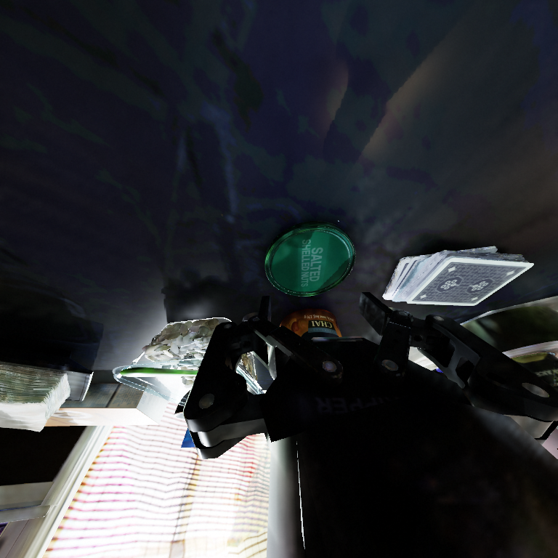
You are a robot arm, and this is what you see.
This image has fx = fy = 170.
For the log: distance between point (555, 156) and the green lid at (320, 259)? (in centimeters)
16.6

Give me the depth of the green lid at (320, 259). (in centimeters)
15.7

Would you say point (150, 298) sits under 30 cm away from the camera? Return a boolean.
True

